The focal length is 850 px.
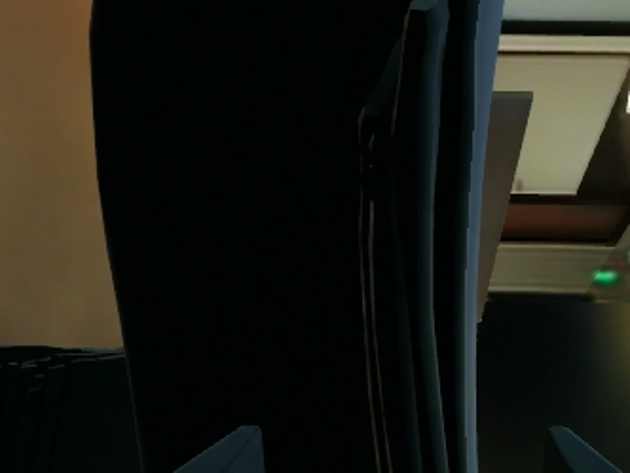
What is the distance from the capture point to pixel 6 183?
1.585 feet

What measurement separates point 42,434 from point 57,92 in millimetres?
255

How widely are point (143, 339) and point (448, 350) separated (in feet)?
0.33

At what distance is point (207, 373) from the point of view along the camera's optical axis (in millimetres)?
209

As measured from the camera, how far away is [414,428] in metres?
0.12

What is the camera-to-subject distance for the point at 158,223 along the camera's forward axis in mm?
194

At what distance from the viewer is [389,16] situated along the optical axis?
0.543ft

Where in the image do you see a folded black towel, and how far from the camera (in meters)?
[315,274], 0.193 meters

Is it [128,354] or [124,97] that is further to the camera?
[128,354]

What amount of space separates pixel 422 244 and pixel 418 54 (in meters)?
0.03

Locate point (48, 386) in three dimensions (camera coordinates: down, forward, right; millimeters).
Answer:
(58, 351, -102)

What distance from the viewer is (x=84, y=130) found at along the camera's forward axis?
1.903 ft

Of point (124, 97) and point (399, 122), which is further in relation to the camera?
point (124, 97)

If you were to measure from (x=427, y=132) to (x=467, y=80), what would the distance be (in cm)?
1.0

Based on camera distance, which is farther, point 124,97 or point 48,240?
point 48,240

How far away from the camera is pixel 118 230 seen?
0.645ft

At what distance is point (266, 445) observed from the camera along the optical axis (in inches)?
8.62

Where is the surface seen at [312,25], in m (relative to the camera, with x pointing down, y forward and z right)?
(-0.042, 0.171, 0.000)
